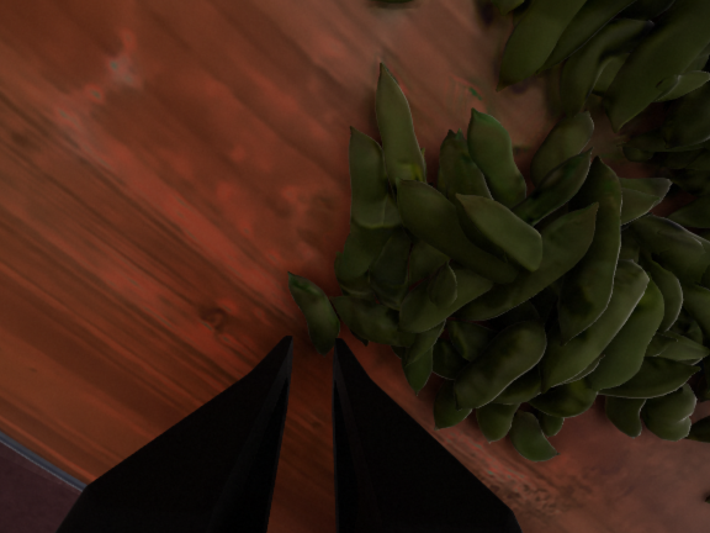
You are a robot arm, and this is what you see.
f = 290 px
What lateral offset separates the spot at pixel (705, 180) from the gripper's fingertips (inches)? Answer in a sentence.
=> For the fingers to line up with the spot at pixel (705, 180), the hand should shift 5.1 inches right.
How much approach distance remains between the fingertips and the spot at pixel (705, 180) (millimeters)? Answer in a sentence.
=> Counting only the direction the gripper points, the spot at pixel (705, 180) is ahead of the jaw tips by 14 millimeters.
